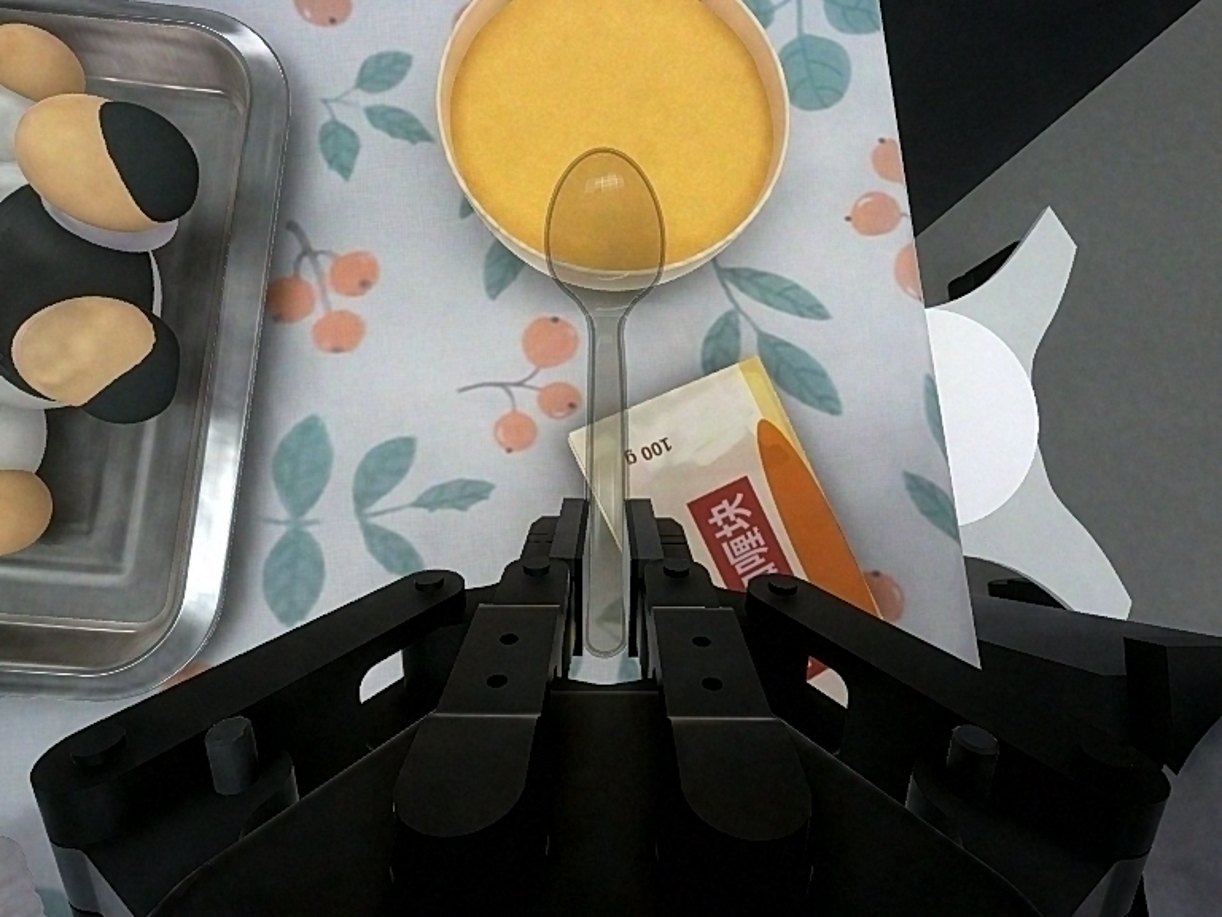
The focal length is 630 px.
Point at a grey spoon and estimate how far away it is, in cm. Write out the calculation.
Location: (600, 238)
Edges: (605, 146), (605, 658)
Size in pixels = 658 - 146 = 512 px
Actual size ~ 13.4 cm
Depth = focal length * actual size / size in pixels = 630 * 13.4 / 512 = 16.5 cm
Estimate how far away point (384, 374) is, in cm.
24.9
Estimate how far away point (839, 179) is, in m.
0.267
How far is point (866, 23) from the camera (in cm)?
27.5
